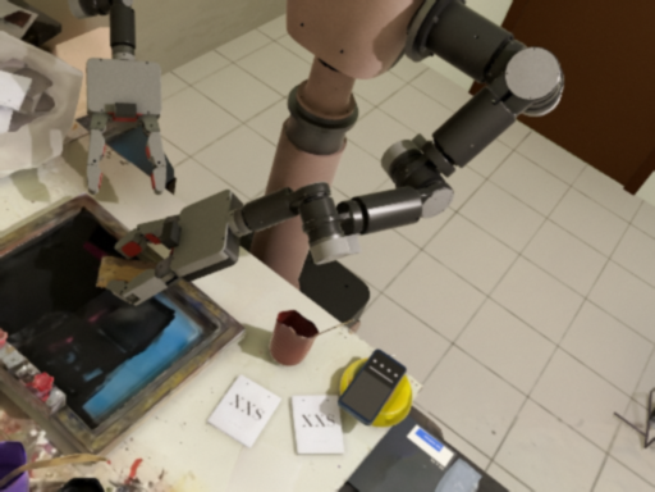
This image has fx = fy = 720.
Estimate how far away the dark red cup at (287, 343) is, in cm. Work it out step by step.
Real span ≈ 10.4 cm
Endpoints: (278, 362), (302, 315)
Apparent span = √((302 - 278)² + (362 - 315)²) = 53 px
Distance from the camera = focal length · real span / apparent span = 720 · 10.4 / 53 = 141.3 cm
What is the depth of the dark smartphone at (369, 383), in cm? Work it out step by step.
Real span ≈ 7.2 cm
Endpoints: (357, 374), (389, 397)
Apparent span = √((389 - 357)² + (397 - 374)²) = 39 px
Distance from the camera = focal length · real span / apparent span = 720 · 7.2 / 39 = 132.9 cm
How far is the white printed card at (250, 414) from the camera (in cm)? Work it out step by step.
Real span ≈ 8.7 cm
Endpoints: (224, 397), (265, 424)
Apparent span = √((265 - 224)² + (424 - 397)²) = 49 px
Distance from the camera = focal length · real span / apparent span = 720 · 8.7 / 49 = 127.8 cm
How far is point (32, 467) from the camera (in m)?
0.984
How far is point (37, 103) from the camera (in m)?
1.604
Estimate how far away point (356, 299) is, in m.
2.178
